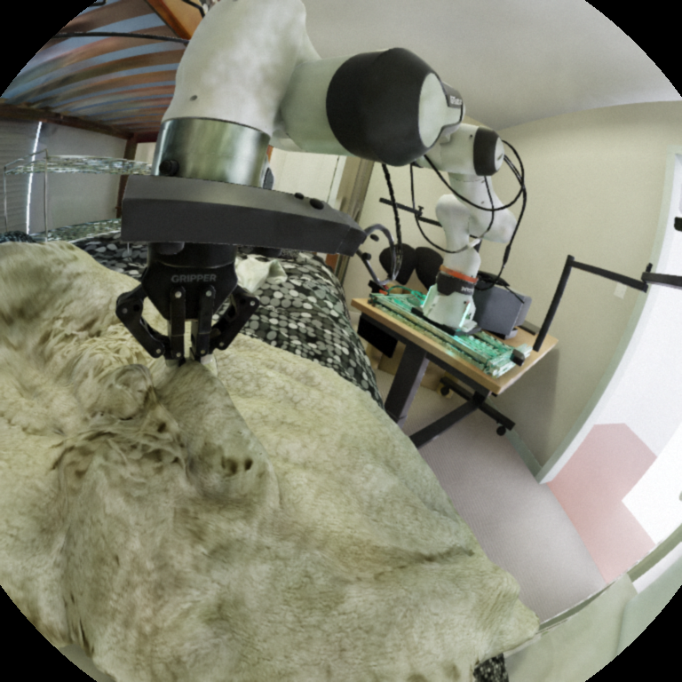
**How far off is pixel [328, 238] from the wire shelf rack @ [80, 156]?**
I'd say 66.8 centimeters.

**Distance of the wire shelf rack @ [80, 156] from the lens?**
Approximately 34.4 centimeters.

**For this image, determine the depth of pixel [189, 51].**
Roughly 10.3 centimeters.

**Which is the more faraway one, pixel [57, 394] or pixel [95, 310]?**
Farther: pixel [95, 310]

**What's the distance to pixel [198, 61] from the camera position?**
10.6 centimeters, roughly.

